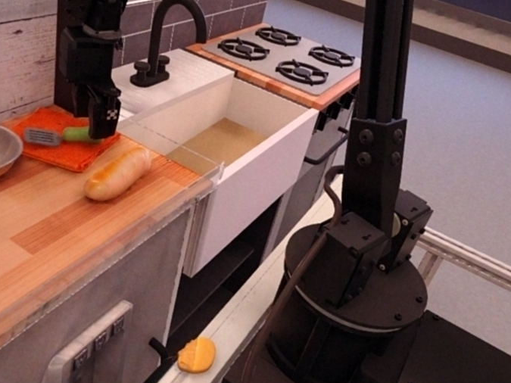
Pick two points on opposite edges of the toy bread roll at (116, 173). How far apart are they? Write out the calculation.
Real span: about 3.3 cm
Edges: (109, 162), (127, 188)
Apparent span = sqrt((127 - 109)^2 + (188 - 162)^2) = 32 px
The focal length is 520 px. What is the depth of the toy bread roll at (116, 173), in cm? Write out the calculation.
Depth = focal length * real span / apparent span = 520 * 3.3 / 32 = 53.6 cm
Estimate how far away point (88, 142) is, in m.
0.597
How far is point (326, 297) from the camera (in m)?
0.317
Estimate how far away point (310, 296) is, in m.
0.326
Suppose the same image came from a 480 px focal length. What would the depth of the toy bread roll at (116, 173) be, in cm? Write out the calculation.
Depth = focal length * real span / apparent span = 480 * 3.3 / 32 = 49.5 cm
